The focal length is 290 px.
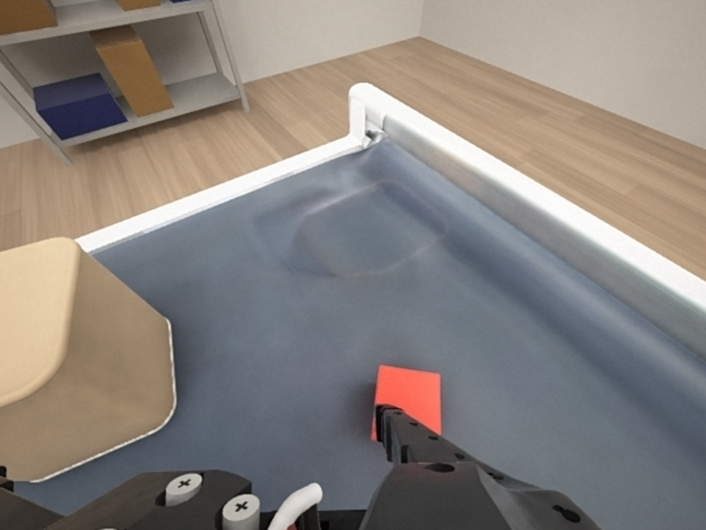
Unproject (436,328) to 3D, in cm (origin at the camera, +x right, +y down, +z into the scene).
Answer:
(5.5, 4.2, 18.9)

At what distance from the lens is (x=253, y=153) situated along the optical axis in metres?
1.594

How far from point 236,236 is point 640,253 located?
0.936 ft

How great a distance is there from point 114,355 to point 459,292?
0.197 metres

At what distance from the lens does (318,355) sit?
179 millimetres

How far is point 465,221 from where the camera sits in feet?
0.796

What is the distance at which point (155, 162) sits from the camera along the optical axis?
1555 mm

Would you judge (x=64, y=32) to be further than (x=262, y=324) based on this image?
Yes

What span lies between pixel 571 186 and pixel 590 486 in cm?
163.4

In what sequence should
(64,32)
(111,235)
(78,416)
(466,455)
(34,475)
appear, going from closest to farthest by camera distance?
(466,455) → (78,416) → (34,475) → (111,235) → (64,32)

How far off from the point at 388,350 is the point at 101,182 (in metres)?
1.863

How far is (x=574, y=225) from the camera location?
0.657ft

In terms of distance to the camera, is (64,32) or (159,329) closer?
(159,329)

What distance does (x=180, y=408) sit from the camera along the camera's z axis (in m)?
0.162

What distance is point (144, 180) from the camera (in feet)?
4.798

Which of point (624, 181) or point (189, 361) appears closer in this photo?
point (189, 361)

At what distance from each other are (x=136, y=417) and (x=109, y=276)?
0.069m

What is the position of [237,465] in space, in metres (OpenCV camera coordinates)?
(-0.058, 0.101, 0.146)

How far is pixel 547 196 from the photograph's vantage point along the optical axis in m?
0.218

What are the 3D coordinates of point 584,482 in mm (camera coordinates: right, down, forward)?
(113, 106, 140)

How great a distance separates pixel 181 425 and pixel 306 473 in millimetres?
73

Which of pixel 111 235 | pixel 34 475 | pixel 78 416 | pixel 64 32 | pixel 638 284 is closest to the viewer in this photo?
pixel 78 416

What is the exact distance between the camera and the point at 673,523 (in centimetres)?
13.0
